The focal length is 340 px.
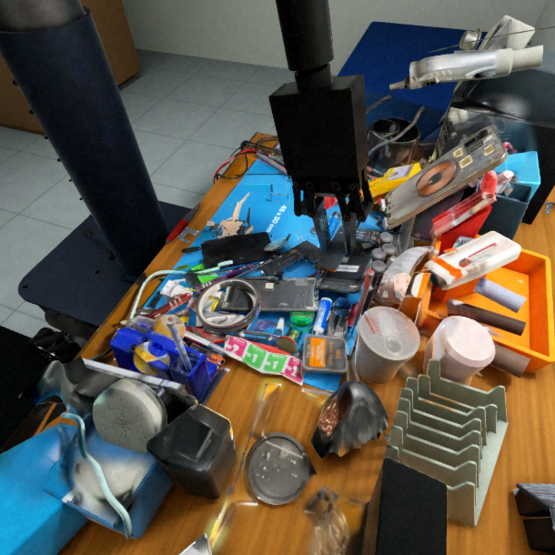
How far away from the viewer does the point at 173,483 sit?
1.150 ft

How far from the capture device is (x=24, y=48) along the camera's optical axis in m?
0.524

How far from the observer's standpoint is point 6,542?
26.9 centimetres

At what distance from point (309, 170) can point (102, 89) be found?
0.450 metres

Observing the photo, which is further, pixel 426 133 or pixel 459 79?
pixel 426 133

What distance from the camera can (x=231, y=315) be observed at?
471 mm

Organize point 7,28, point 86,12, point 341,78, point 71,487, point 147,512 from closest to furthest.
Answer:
1. point 71,487
2. point 147,512
3. point 341,78
4. point 7,28
5. point 86,12

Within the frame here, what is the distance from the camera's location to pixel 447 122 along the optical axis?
542mm

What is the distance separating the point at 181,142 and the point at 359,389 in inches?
73.52

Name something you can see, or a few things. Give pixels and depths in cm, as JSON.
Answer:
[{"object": "slotted rack", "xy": [449, 430], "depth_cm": 35.8}]

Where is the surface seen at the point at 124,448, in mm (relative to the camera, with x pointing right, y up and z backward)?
(-138, -154, -309)

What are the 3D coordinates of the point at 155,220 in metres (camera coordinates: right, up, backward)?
(-0.302, 0.139, -0.852)

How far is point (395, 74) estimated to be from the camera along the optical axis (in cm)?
159.2

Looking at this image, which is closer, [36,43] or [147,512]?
[147,512]

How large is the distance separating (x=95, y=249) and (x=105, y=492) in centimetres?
88.9

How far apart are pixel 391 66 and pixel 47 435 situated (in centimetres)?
190.7

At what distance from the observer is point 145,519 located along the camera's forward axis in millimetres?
318

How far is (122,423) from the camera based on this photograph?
0.303 m
